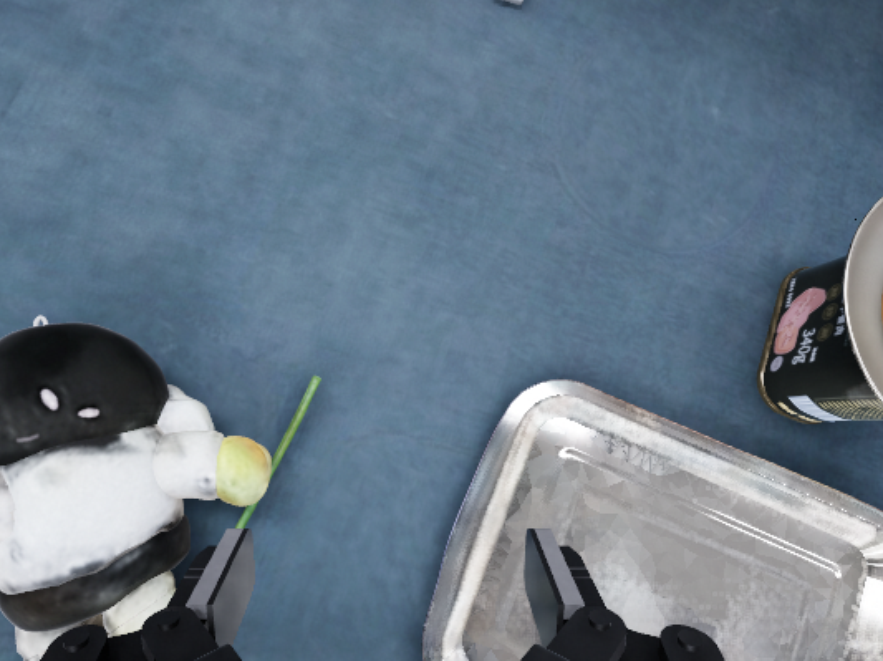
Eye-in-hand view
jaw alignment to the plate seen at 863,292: 21.9 cm to the right; 6.7 cm up
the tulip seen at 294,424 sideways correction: 5.4 cm to the left
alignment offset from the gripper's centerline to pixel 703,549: 17.8 cm to the right; 8.8 cm down
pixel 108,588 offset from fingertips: 12.5 cm to the left; 5.8 cm down; 5.4 cm forward
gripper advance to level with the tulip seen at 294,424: 12.2 cm
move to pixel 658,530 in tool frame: 15.2 cm to the right; 7.8 cm down; 13.2 cm forward
